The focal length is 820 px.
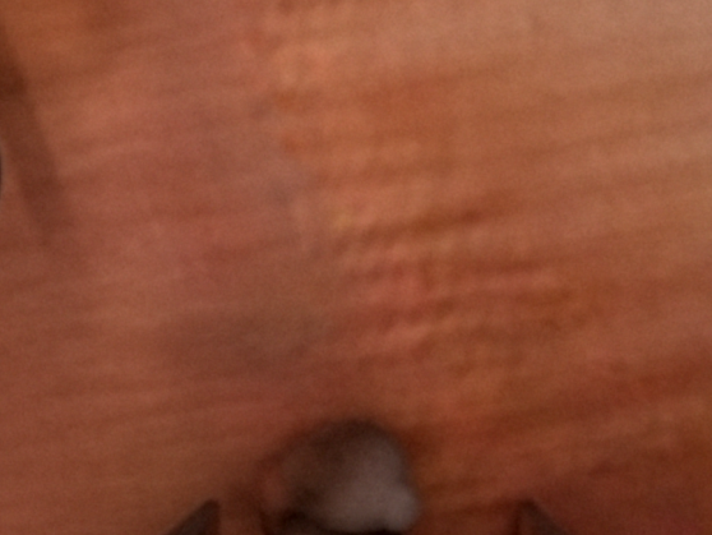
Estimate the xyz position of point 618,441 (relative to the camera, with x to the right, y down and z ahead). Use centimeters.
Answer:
(5.5, 3.6, 17.1)

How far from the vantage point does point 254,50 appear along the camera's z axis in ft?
0.460

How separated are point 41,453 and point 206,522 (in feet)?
0.137

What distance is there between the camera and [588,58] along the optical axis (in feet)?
0.453

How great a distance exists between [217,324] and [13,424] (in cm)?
5.1

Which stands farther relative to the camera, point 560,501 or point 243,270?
point 560,501

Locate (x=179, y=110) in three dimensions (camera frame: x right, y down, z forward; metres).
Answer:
(-0.031, -0.028, 0.145)

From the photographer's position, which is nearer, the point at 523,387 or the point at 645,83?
the point at 645,83

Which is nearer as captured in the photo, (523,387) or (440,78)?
(440,78)

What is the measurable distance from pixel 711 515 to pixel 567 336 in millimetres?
56

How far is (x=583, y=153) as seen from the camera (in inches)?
5.72

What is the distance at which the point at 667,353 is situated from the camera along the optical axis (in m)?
0.162

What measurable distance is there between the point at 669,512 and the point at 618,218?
2.80 inches

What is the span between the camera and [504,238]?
6.02 inches

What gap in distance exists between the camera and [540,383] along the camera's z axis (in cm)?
16.6

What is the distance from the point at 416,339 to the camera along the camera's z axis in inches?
6.41

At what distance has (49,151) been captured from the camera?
0.491 feet

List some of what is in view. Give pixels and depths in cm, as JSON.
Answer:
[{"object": "brown toy monkey", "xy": [356, 479], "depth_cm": 15.1}]
